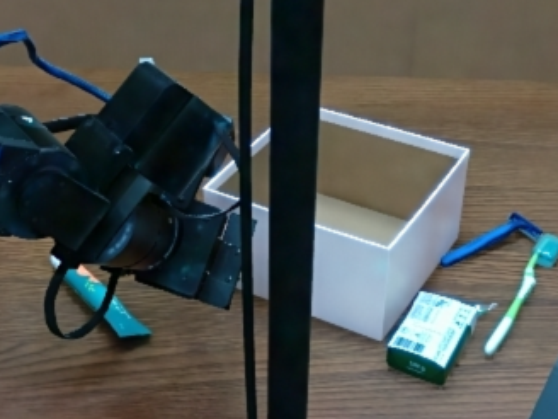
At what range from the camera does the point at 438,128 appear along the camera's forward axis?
4.079 feet

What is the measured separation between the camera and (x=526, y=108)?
1.288 metres

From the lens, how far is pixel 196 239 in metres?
0.740

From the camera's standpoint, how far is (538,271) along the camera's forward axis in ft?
3.329

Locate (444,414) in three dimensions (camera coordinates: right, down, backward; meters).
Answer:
(0.136, 0.168, -0.854)

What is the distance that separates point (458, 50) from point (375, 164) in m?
0.340

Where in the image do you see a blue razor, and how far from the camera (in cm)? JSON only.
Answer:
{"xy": [521, 222], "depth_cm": 105.6}

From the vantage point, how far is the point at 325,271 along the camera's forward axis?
0.915 metres

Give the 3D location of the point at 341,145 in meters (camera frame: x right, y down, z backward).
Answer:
(0.063, -0.065, -1.072)

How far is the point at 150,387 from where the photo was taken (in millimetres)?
875

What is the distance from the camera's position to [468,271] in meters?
1.013

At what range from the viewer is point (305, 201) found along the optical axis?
51.3cm

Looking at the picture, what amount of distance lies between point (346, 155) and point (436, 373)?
28.6 cm

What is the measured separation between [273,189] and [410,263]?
1.445ft
